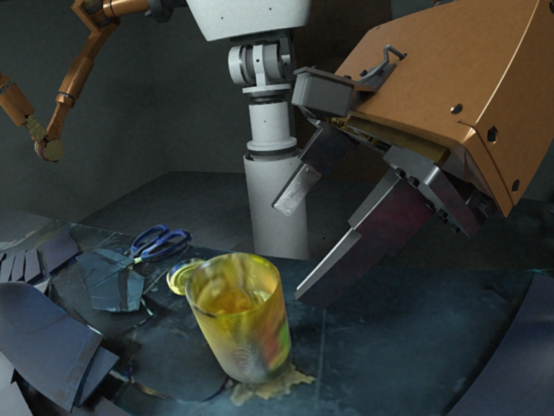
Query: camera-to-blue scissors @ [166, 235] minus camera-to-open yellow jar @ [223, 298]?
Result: 190 mm.
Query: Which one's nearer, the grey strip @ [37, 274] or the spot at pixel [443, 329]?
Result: The spot at pixel [443, 329].
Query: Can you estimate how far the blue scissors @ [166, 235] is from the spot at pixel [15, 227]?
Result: 610 mm.
